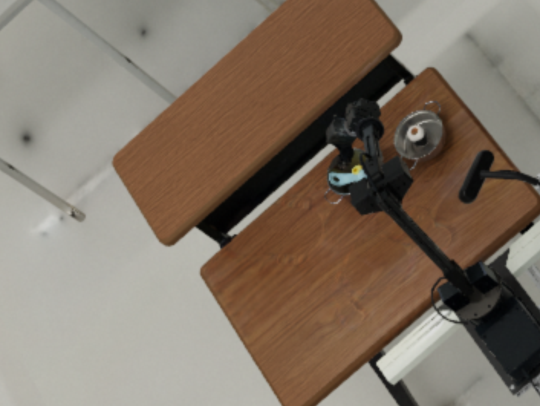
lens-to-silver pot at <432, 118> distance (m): 3.56
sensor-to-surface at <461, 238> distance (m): 3.44
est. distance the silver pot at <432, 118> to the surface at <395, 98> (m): 0.11
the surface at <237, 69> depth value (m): 3.70
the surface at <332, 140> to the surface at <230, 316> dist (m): 0.45
